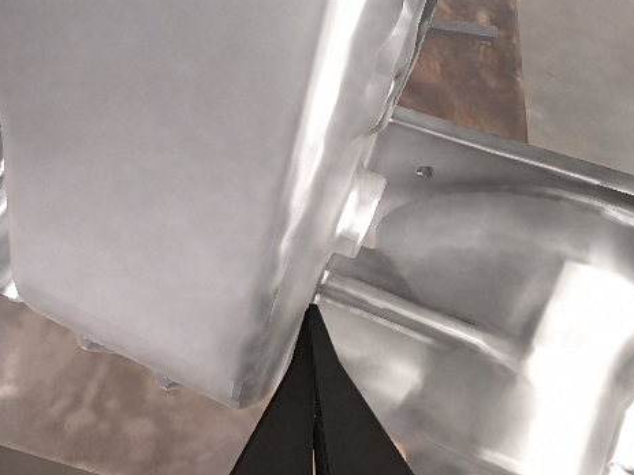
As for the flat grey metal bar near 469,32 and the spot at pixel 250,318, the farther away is the flat grey metal bar near 469,32.
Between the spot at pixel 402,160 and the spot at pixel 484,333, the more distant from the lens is the spot at pixel 402,160.
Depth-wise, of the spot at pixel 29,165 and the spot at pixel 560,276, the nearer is the spot at pixel 29,165.
